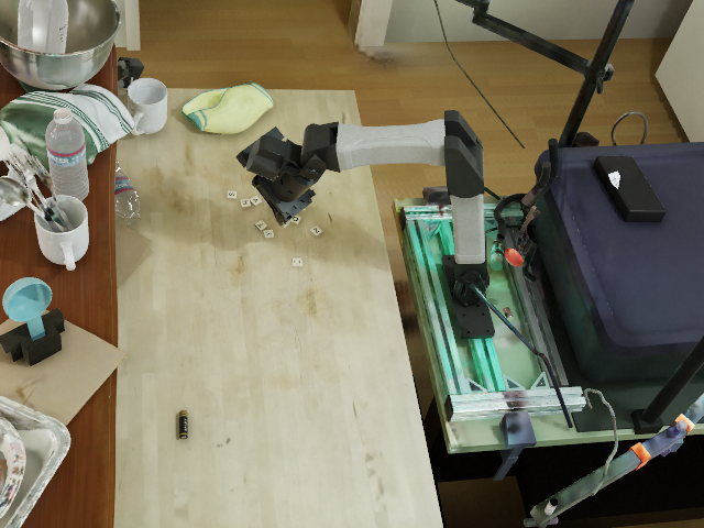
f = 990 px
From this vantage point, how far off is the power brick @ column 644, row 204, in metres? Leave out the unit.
1.94
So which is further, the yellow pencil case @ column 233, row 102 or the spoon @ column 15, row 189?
yellow pencil case
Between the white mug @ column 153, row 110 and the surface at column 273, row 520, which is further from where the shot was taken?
white mug @ column 153, row 110
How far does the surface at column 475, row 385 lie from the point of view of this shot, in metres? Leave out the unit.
1.87
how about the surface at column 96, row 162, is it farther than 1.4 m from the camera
Yes
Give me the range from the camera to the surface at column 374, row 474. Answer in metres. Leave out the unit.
1.69
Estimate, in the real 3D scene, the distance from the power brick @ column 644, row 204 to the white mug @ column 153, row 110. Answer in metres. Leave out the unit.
1.00
